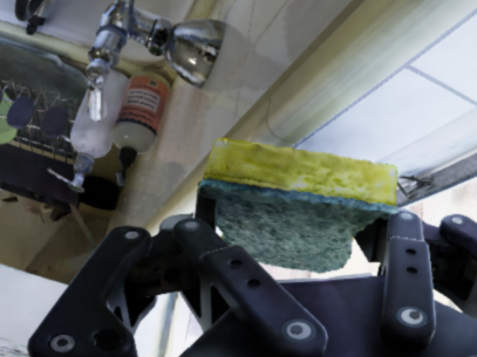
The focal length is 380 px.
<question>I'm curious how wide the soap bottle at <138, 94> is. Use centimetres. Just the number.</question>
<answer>6.6</answer>
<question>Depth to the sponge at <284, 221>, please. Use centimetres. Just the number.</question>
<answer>15.0</answer>
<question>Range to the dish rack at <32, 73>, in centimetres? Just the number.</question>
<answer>60.8</answer>
